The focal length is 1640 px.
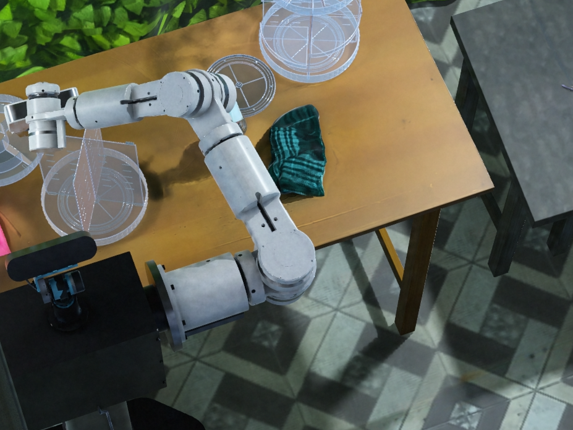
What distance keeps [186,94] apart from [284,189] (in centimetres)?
59.8

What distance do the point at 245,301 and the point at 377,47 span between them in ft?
3.264

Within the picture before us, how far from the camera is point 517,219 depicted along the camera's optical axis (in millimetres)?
4249

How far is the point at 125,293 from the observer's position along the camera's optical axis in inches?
115.40

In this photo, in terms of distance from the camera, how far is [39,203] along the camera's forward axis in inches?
141.60

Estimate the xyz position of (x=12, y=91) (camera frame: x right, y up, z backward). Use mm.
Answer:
(-624, 281, -3726)

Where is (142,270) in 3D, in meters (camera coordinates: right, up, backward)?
(-0.310, -0.118, -3.528)

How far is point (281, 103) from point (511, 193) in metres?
0.763

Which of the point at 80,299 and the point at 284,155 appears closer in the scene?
the point at 80,299

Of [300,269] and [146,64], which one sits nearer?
[300,269]

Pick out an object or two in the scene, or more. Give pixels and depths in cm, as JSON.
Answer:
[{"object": "green plaid cloth", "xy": [300, 161], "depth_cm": 358.4}]

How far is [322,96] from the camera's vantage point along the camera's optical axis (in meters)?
3.731

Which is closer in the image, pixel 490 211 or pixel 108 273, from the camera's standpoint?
pixel 108 273

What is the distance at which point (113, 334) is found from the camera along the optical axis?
9.500 ft

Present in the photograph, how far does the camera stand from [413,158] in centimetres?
366.2

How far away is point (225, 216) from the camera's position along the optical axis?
11.773 feet

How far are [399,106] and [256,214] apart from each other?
0.811 m

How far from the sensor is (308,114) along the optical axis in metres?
3.678
